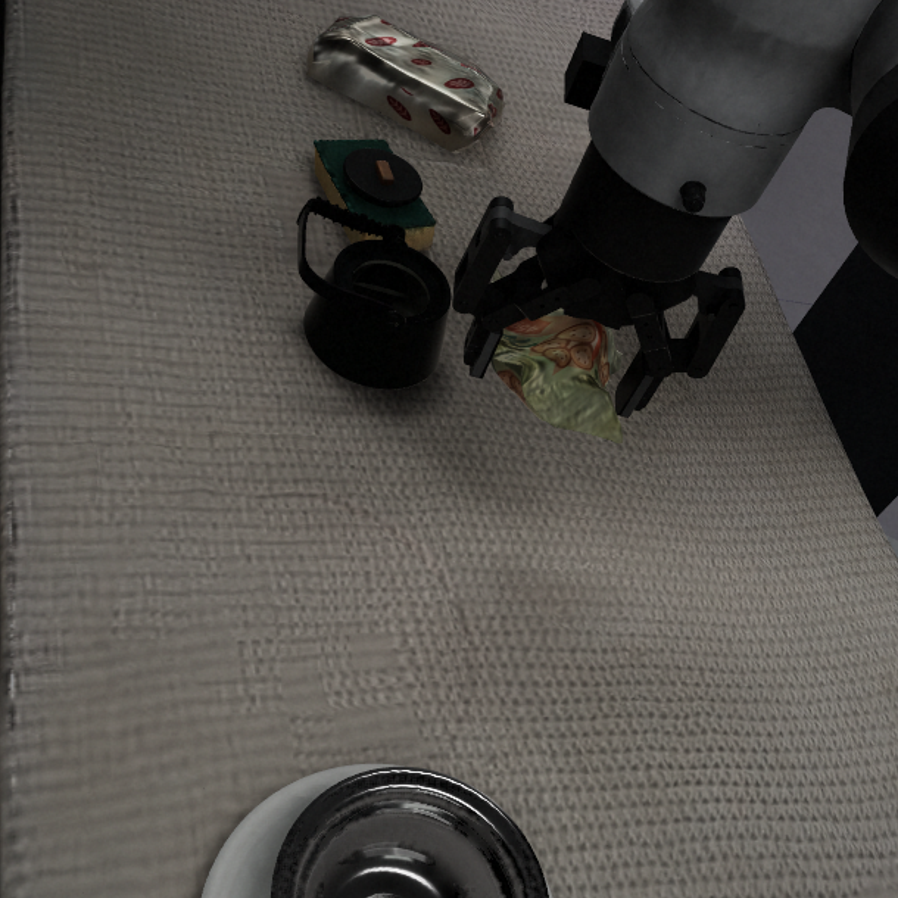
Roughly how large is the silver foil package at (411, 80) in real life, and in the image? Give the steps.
Real size ~ 15.6 cm
Opposite edges: (322, 33), (497, 126)
Apparent size = sqrt((497 - 322)**2 + (126 - 33)**2) = 198 px
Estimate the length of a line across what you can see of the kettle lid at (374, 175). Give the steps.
Real size ~ 5.8 cm
Opposite edges: (343, 165), (420, 191)
Apparent size = sqrt((420 - 343)**2 + (191 - 165)**2) = 81 px
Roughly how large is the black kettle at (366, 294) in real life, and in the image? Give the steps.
Real size ~ 10.7 cm
Opposite edges: (337, 375), (392, 224)
Apparent size = sqrt((392 - 337)**2 + (375 - 224)**2) = 161 px
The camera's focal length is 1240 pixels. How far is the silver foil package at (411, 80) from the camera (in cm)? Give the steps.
Distance from the camera = focal length * real size / apparent size = 1240 * 15.6 / 198 = 97.7 cm
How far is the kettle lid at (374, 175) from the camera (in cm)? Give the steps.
Distance from the camera = focal length * real size / apparent size = 1240 * 5.8 / 81 = 88.8 cm
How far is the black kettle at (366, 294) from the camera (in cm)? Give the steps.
Distance from the camera = focal length * real size / apparent size = 1240 * 10.7 / 161 = 82.4 cm
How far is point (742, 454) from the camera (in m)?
0.910
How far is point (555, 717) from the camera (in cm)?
71.3
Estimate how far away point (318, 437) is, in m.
0.776
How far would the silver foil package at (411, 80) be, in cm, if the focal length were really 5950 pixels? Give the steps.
Distance from the camera = focal length * real size / apparent size = 5950 * 15.6 / 198 = 468.8 cm
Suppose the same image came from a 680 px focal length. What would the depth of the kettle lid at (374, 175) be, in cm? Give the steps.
Distance from the camera = focal length * real size / apparent size = 680 * 5.8 / 81 = 48.7 cm
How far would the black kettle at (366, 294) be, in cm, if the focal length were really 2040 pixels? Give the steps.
Distance from the camera = focal length * real size / apparent size = 2040 * 10.7 / 161 = 135.6 cm
